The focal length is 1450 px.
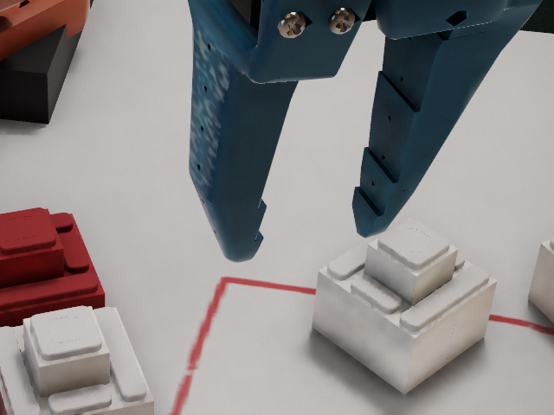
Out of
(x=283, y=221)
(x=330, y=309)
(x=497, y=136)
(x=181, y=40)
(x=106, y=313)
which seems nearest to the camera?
(x=106, y=313)

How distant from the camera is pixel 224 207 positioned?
301mm

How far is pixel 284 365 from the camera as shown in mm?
361

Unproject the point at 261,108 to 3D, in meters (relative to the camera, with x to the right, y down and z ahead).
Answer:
(-0.003, -0.020, 0.284)

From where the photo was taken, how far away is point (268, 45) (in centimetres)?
25.8

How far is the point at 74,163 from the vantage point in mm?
418

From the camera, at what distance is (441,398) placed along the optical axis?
356 millimetres

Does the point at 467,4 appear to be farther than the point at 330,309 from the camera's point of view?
No

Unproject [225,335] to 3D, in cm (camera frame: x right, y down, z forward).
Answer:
(-1.3, 3.3, 36.7)

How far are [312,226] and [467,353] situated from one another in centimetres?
6.1

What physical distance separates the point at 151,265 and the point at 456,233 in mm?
87

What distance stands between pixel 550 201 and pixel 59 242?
0.499ft

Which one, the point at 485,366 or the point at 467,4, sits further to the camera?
the point at 485,366

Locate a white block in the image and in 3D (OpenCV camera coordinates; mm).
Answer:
[421, 321], at (34, 27, 345)

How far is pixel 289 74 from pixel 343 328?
11.1cm

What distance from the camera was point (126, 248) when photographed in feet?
1.28

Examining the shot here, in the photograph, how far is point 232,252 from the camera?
314mm

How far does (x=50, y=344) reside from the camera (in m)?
0.32
